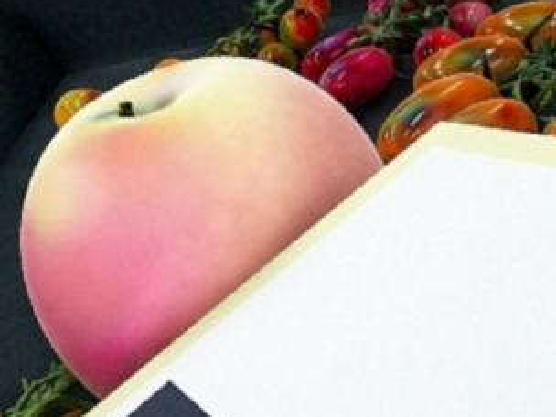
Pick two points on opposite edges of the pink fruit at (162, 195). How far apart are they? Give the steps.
Real size ≈ 7.2 cm
Endpoints: (32, 304), (304, 78)
Size in the image = √((304 - 32)² + (304 - 78)²) = 354 px
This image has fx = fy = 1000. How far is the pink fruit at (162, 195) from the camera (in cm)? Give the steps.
Distance from the camera = focal length · real size / size in the image = 1000 · 7.2 / 354 = 20.3 cm
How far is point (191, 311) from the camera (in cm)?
18.2
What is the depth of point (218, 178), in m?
0.184
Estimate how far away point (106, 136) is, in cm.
20.0
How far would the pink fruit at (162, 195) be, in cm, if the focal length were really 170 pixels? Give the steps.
Distance from the camera = focal length · real size / size in the image = 170 · 7.2 / 354 = 3.5 cm
